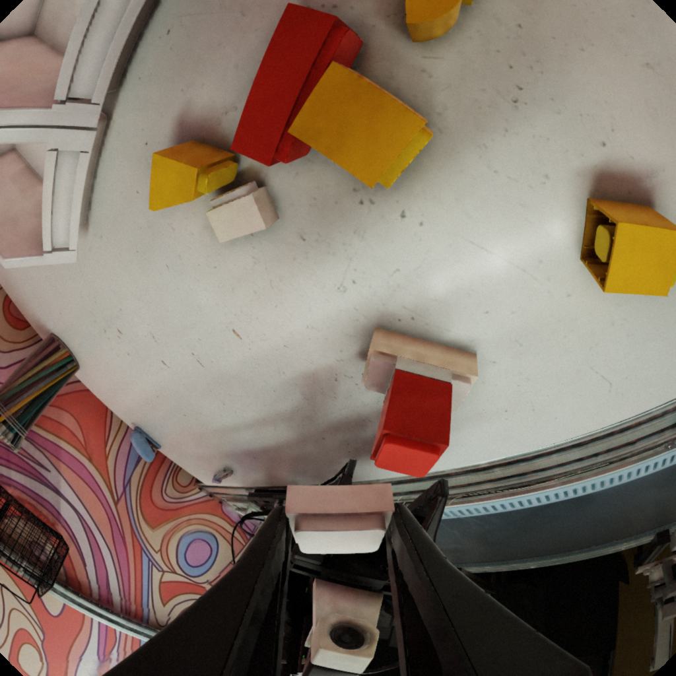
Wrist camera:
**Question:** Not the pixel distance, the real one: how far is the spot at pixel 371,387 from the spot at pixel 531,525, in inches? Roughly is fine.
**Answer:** 15

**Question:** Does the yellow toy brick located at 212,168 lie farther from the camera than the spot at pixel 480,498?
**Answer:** Nope.

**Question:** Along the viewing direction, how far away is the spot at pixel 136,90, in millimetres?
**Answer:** 118

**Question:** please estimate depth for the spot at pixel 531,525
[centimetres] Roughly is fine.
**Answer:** 34

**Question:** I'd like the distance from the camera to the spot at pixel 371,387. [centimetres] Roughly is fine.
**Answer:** 19

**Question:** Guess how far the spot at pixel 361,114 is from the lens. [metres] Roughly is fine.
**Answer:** 0.09

